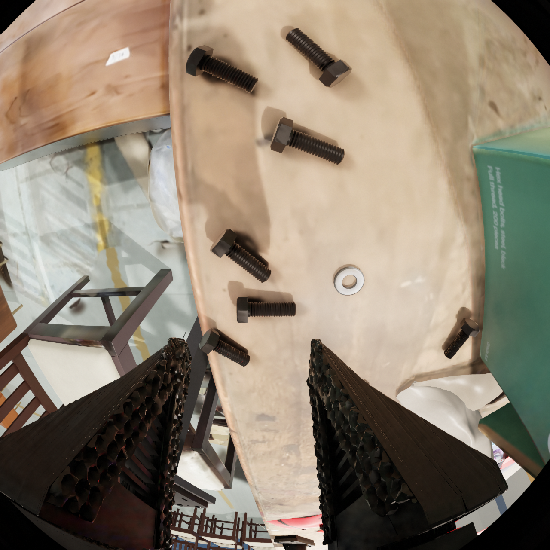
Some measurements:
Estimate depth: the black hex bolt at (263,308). I'd say 134 mm.
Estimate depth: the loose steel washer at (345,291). I'd say 136 mm.
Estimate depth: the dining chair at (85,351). I'd say 575 mm.
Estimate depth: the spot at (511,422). I'd say 144 mm.
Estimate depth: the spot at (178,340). I'd say 87 mm.
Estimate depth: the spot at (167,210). I'd say 696 mm.
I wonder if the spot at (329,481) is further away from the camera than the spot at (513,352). no
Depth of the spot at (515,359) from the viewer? Its depth is about 109 mm.
